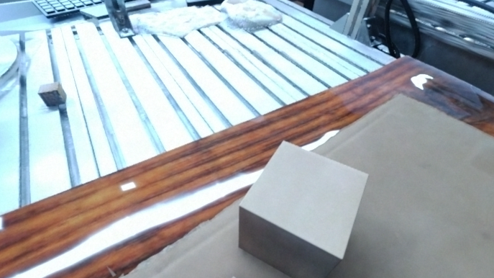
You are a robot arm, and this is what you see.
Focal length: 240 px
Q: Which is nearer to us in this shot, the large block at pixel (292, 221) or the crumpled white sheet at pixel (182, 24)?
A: The large block.
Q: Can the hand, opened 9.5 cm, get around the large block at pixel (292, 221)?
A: Yes.
